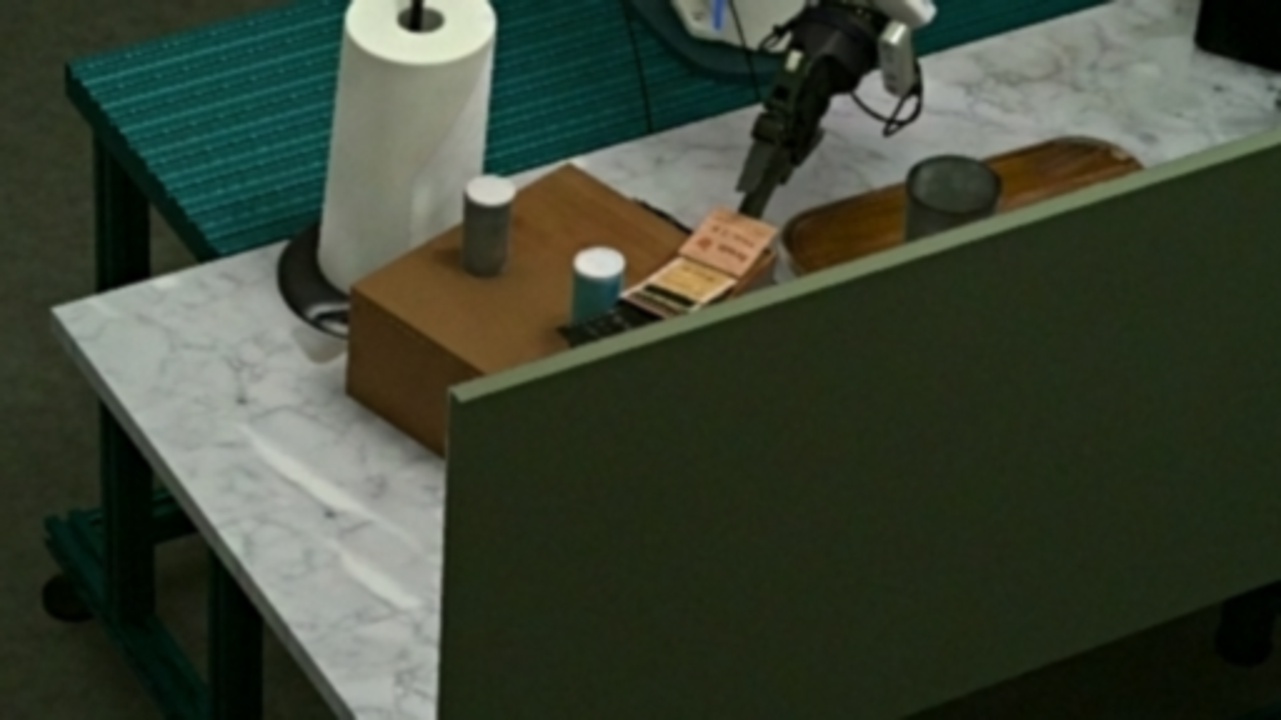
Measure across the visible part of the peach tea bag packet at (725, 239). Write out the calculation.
Real size ≈ 6.3 cm
Endpoints: (698, 229), (760, 253)
Size in pixels = √((760 - 698)² + (253 - 229)²) = 66 px
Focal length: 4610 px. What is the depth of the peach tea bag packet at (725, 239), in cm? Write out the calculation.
Depth = focal length · real size / size in pixels = 4610 · 6.3 / 66 = 440.0 cm
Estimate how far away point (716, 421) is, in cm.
369.2
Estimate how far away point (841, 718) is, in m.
4.00
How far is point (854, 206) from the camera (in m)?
4.51
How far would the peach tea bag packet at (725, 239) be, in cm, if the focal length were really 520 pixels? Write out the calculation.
Depth = focal length · real size / size in pixels = 520 · 6.3 / 66 = 49.6 cm
